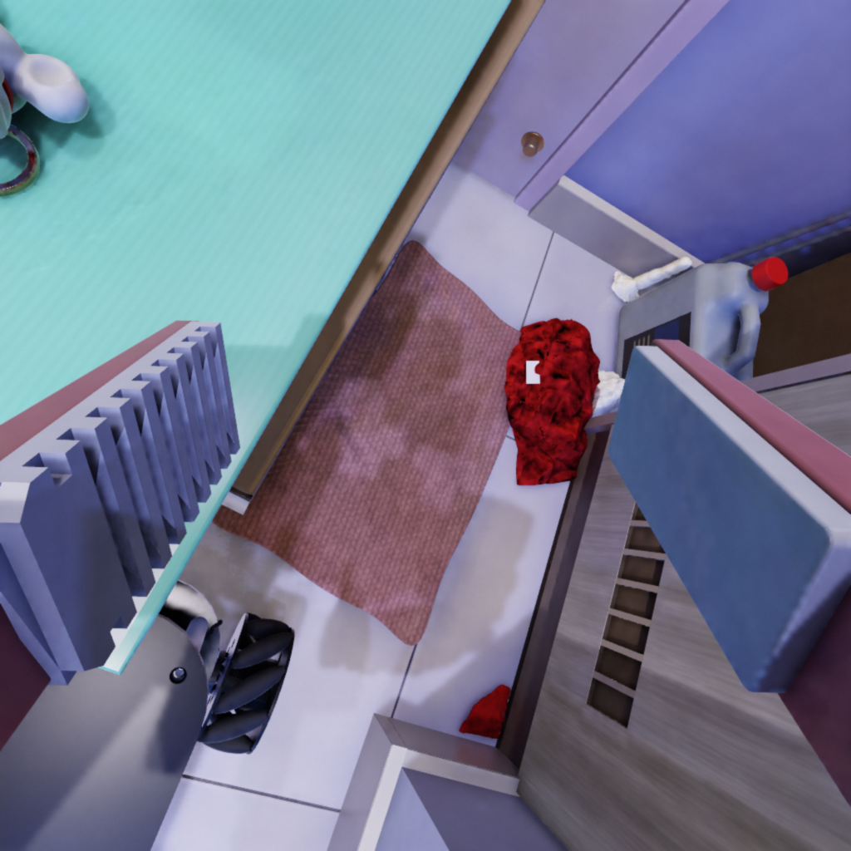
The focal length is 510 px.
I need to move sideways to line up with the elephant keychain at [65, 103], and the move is 10.4 cm left.
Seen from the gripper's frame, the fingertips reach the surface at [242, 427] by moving 5.8 cm left, 4.5 cm down and 7.1 cm forward.
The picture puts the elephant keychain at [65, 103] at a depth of 14.6 cm.
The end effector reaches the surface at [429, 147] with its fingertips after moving 0.1 cm right, 3.2 cm up and 23.0 cm forward.
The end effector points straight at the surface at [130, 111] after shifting 9.9 cm left and 4.3 cm up.
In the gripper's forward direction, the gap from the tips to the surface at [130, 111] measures 13.0 cm.
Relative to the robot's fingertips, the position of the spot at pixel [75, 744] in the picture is lower.
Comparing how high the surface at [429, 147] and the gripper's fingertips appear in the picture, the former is higher.
